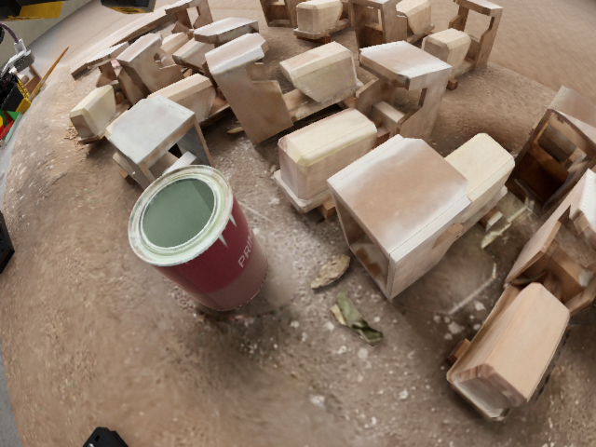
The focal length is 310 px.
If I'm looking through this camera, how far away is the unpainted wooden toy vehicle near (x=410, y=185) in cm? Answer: approximately 23.9 centimeters
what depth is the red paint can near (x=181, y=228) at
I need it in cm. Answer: approximately 38.6 centimeters
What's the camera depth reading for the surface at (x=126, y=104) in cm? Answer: approximately 68.1 centimeters
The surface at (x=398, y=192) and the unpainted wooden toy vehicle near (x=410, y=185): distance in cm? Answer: approximately 1.2 centimeters
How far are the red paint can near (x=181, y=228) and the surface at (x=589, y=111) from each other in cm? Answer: approximately 56.9 centimeters
